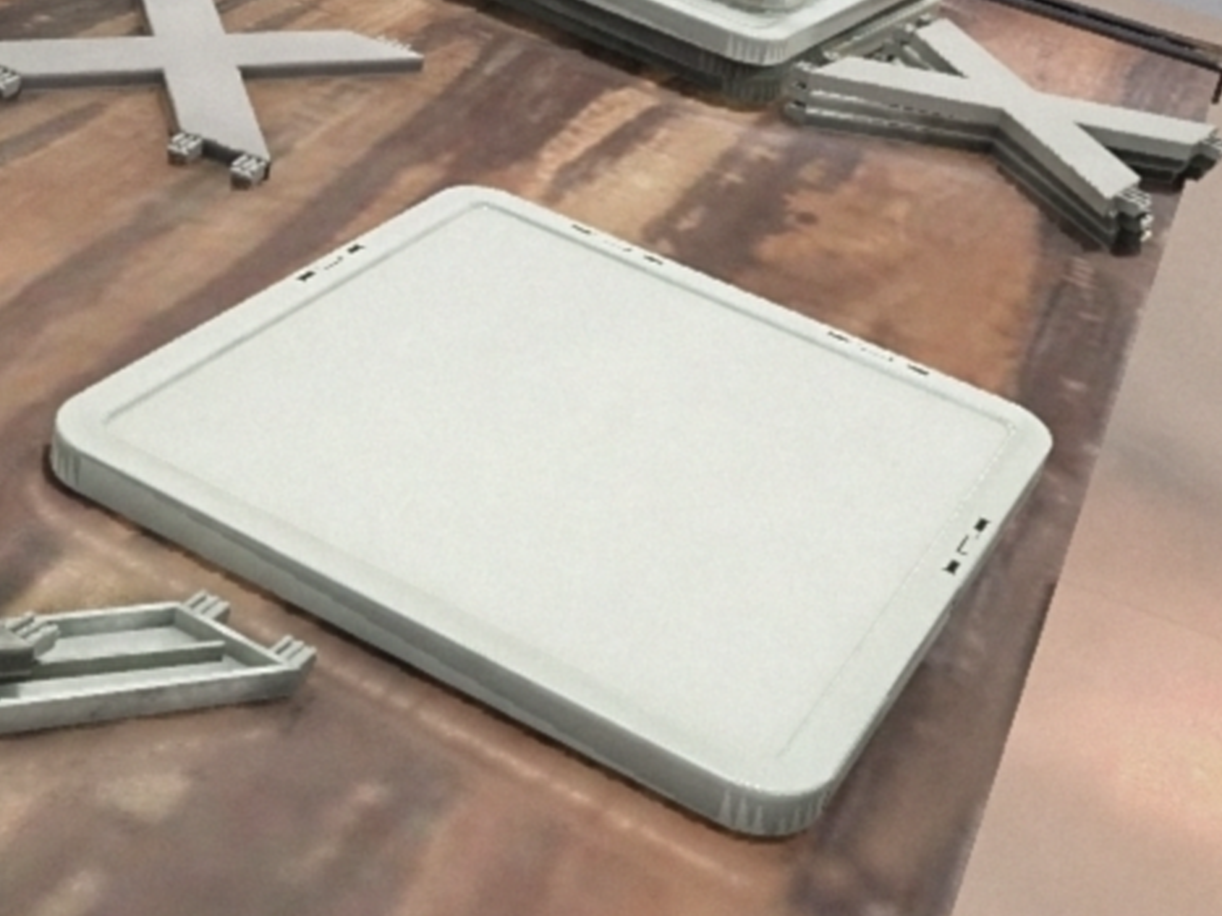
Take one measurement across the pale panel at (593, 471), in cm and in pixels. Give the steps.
Actual size ≈ 24.3 cm
Endpoints: (254, 296), (929, 646)
Apparent size = sqrt((929 - 254)^2 + (646 - 296)^2) = 760 px
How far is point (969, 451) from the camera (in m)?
0.698
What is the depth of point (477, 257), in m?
0.753
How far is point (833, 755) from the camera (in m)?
0.532
